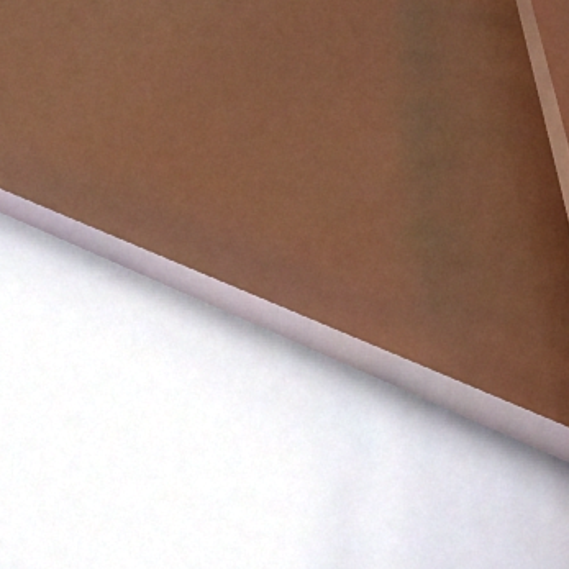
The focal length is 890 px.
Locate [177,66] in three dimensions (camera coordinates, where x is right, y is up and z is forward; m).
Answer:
(-0.024, 0.048, 0.203)

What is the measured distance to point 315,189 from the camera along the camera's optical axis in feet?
0.551

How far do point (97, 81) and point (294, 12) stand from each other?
0.048 metres

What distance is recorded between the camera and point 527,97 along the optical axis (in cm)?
17.8

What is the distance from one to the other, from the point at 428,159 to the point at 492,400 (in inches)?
2.16

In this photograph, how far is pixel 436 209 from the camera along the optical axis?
16.0 cm

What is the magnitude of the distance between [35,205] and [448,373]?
0.090 metres

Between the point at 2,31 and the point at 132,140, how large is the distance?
65 millimetres

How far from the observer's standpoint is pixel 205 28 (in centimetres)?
21.3

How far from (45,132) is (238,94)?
0.042 meters

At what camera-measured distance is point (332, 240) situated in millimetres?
158

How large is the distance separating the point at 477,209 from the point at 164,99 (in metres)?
0.074

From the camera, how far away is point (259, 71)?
197 mm

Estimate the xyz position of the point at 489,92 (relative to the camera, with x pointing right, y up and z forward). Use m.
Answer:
(0.039, 0.036, 0.181)

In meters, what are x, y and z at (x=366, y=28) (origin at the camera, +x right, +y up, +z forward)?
(0.017, 0.055, 0.203)

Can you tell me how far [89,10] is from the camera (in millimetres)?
227

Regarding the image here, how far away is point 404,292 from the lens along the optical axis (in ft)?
0.483

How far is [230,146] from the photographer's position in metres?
0.180
